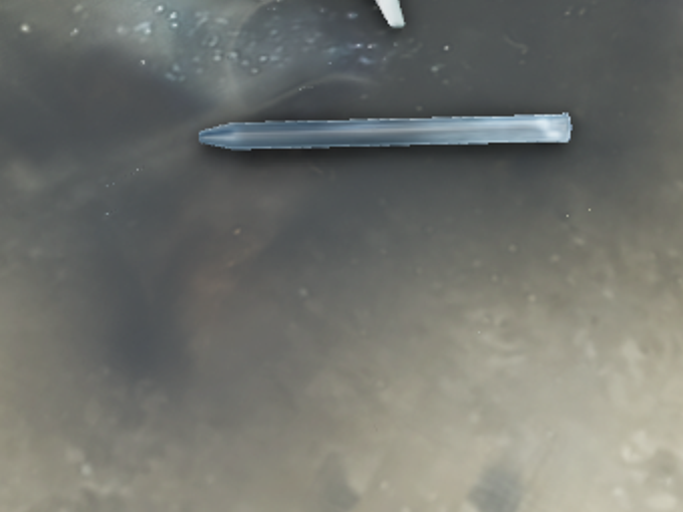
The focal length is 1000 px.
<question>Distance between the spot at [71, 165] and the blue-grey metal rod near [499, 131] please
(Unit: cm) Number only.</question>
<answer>24.9</answer>
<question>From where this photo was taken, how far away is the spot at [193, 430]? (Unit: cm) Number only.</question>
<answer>52.3</answer>
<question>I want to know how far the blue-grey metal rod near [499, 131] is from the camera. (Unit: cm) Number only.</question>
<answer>58.8</answer>
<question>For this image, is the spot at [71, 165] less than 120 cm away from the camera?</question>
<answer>Yes</answer>
